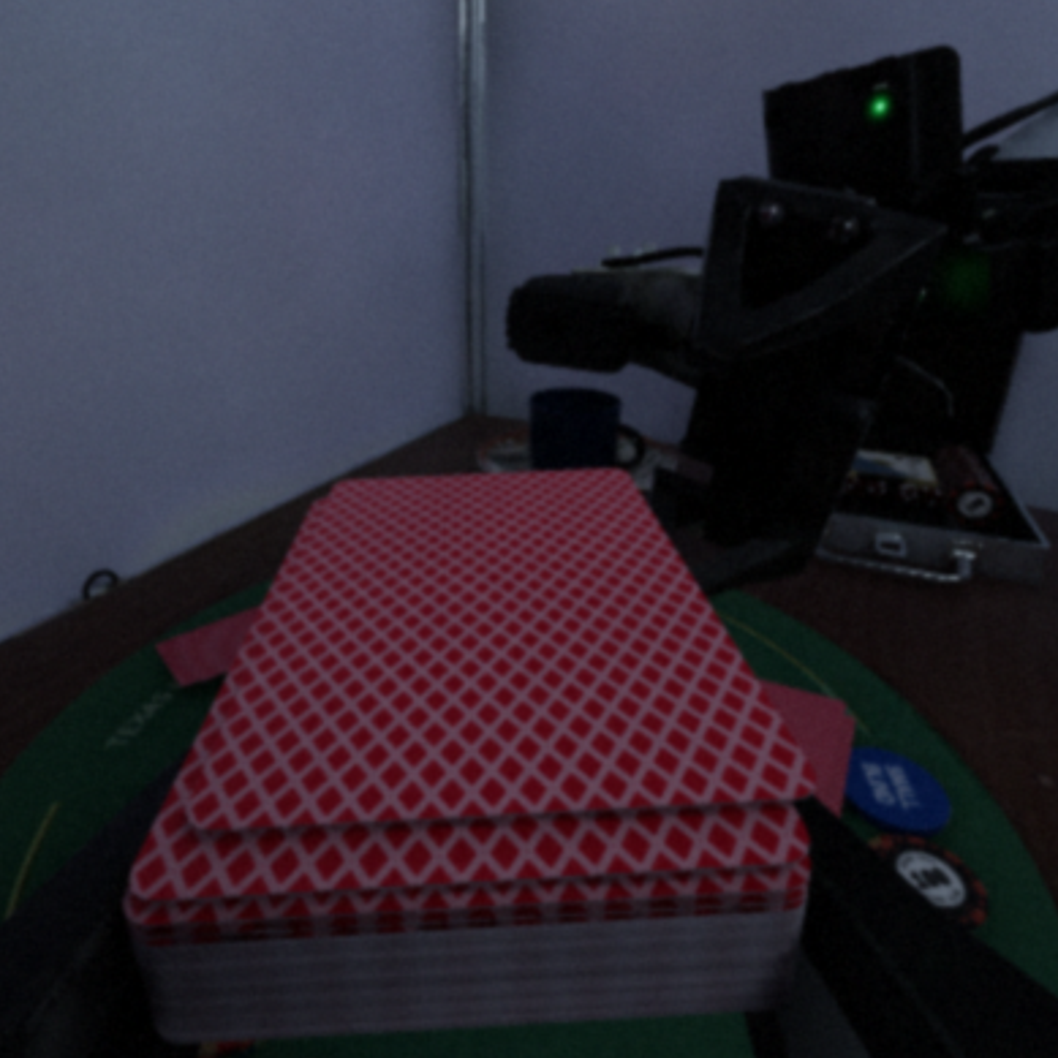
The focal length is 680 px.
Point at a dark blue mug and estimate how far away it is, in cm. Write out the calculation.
Pixel: (580, 441)
Endpoints: (527, 428), (633, 428)
Size in pixels = 633 - 527 = 106 px
Real size ≈ 9.8 cm
Depth = focal length × real size / size in pixels = 680 × 9.8 / 106 = 62.9 cm
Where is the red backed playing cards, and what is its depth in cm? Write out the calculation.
Pixel: (439, 972)
Endpoints: (144, 988), (796, 951)
Size in pixels = √((796 - 144)² + (988 - 951)²) = 653 px
Real size ≈ 5.9 cm
Depth = focal length × real size / size in pixels = 680 × 5.9 / 653 = 6.1 cm
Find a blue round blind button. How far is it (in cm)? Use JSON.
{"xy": [896, 779], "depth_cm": 33.2}
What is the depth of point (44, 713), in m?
0.392
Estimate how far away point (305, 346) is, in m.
0.709
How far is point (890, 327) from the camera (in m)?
0.235
